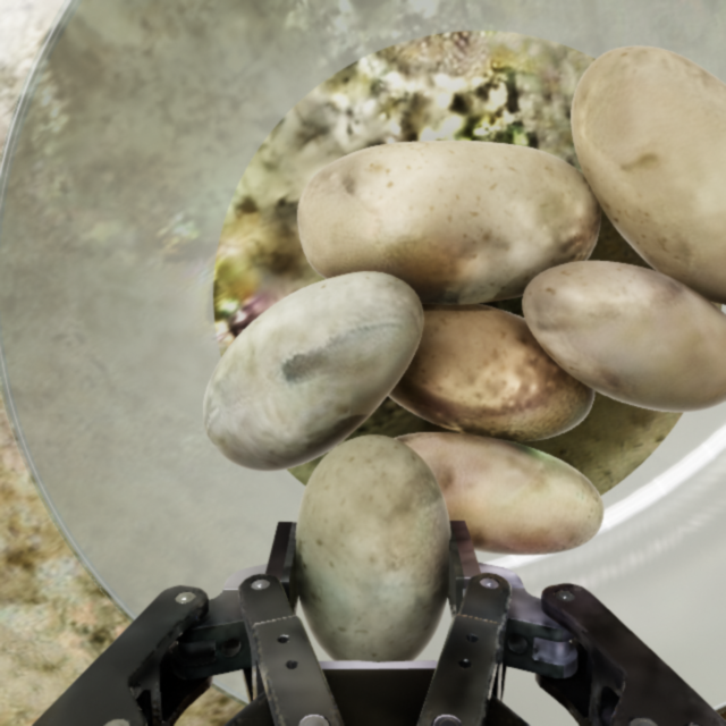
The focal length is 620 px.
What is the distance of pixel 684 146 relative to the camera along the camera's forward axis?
188 millimetres

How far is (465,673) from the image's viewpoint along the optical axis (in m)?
0.130

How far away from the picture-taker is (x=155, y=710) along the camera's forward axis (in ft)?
0.480

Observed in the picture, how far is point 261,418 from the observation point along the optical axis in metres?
0.207

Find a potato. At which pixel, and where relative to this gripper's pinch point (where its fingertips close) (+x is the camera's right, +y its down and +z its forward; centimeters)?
(373, 514), offset (0.0, -1.8, -3.6)

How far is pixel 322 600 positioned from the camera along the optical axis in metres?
0.190

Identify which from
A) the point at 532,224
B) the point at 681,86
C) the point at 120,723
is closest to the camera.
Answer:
the point at 120,723

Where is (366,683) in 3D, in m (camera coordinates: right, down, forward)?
(0.001, 0.071, 0.137)

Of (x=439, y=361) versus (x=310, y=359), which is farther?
(x=439, y=361)

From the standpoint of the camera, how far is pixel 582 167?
0.220 meters

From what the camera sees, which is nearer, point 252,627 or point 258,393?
point 252,627

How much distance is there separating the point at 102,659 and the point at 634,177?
20.3cm

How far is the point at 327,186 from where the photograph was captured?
21.6 centimetres

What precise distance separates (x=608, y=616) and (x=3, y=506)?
0.907 feet

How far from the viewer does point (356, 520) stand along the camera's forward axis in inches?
7.21

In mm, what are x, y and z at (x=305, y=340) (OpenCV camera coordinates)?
(-18, -7, 199)

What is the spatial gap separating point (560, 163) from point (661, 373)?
0.081 m
